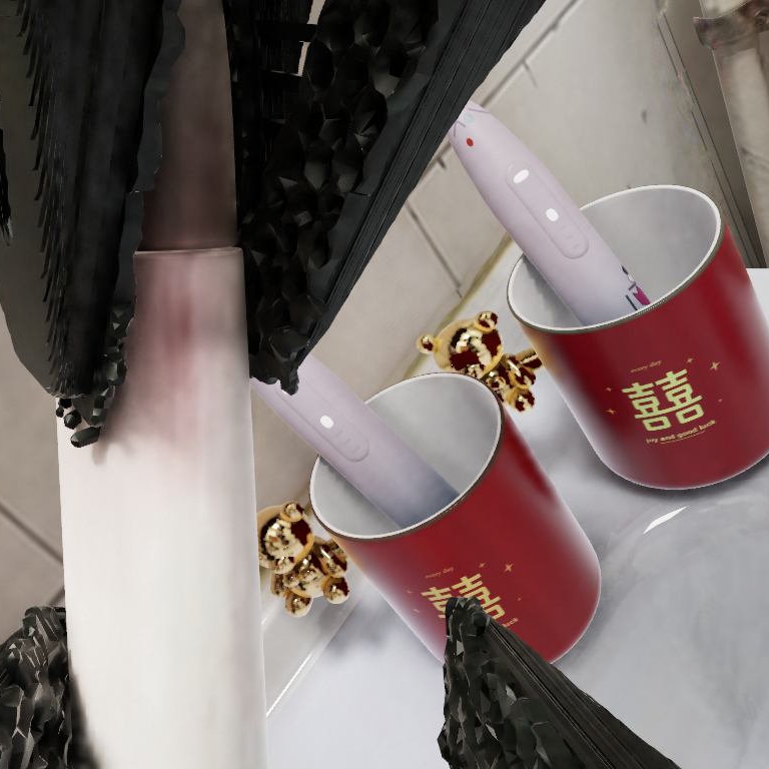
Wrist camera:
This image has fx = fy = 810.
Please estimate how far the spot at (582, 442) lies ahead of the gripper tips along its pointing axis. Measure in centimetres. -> About 25.9 cm.
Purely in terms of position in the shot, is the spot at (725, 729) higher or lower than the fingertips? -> Lower.
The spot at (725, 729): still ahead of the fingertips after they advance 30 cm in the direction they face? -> No.
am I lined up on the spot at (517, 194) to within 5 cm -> No.
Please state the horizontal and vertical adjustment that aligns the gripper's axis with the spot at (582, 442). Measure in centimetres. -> Right 15.6 cm / down 12.8 cm.
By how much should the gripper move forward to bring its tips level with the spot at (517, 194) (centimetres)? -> About 24.4 cm.
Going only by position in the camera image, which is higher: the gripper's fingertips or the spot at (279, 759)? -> The gripper's fingertips.
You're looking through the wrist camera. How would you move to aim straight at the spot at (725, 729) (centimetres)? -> Right 20.7 cm / down 22.7 cm.
